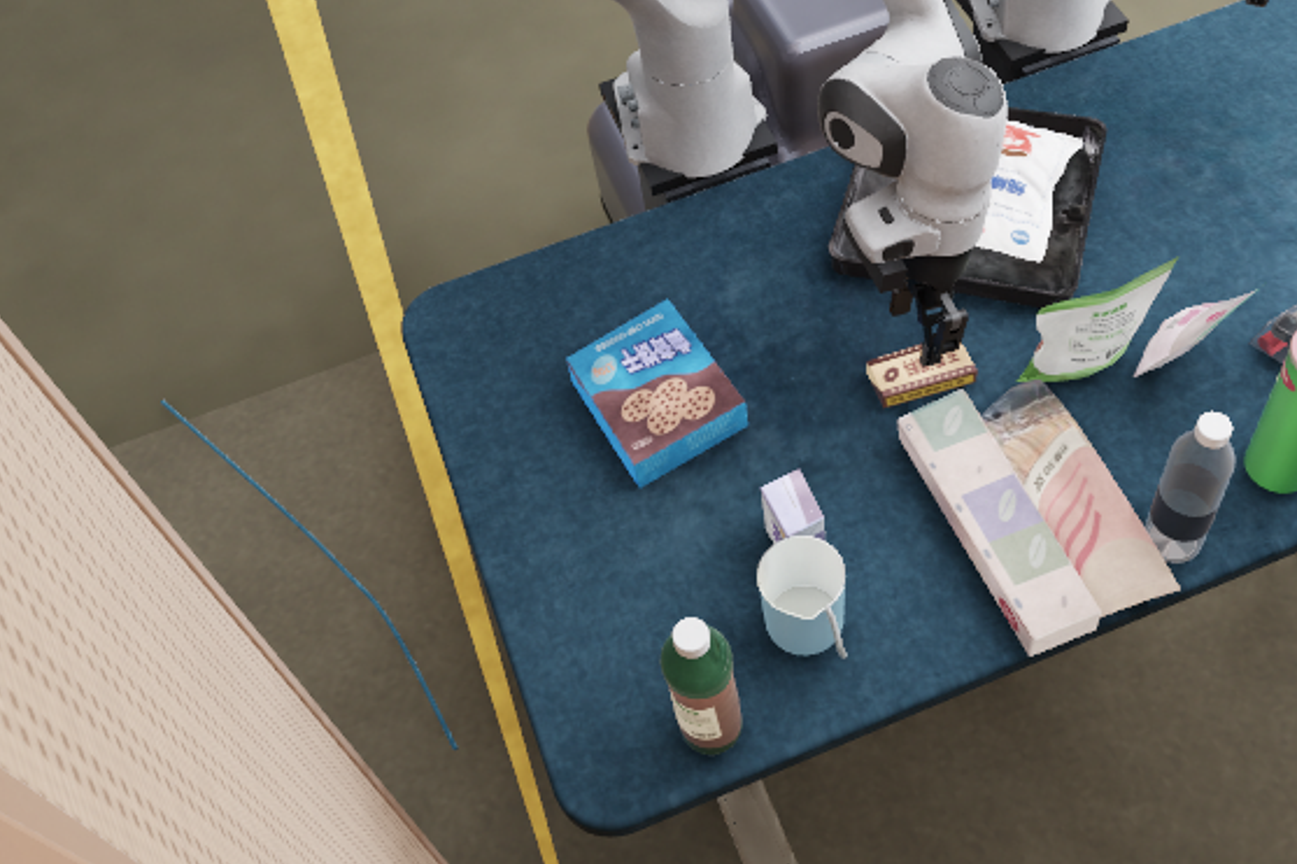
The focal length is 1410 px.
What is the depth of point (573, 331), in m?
1.65
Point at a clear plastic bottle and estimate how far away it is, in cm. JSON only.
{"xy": [1207, 478], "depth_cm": 127.9}
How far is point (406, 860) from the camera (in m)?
1.60
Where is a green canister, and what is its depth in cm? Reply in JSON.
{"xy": [1284, 464], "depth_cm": 140.8}
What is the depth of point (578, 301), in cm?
167.5
